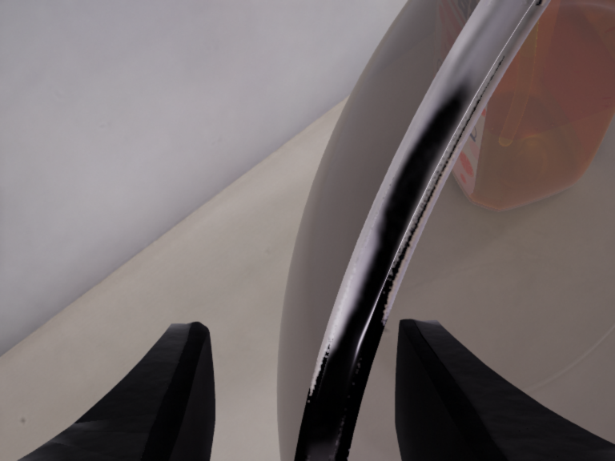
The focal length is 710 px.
Query: What's the distance from my viewpoint to the point at (84, 352), in cm?
Result: 41.0cm
Query: please estimate depth for the point at (194, 449)
In cm, please.
Result: 10.0cm
Query: I'm trying to figure out if the point at (117, 400) or the point at (408, 152) is closer to the camera. Which?
Result: The point at (408, 152)
Query: Which of the point at (371, 242) or the point at (251, 448) is the shorter distance from the camera?
Result: The point at (371, 242)
Query: Between the point at (84, 352) and the point at (442, 76), how far is it, in cm?
Result: 38.1cm
Query: What is the depth value of the point at (442, 76), in cm?
Result: 6.6cm
Query: how far is the point at (371, 242) from the point at (194, 449) in real life
In cm, please.
Result: 4.9cm
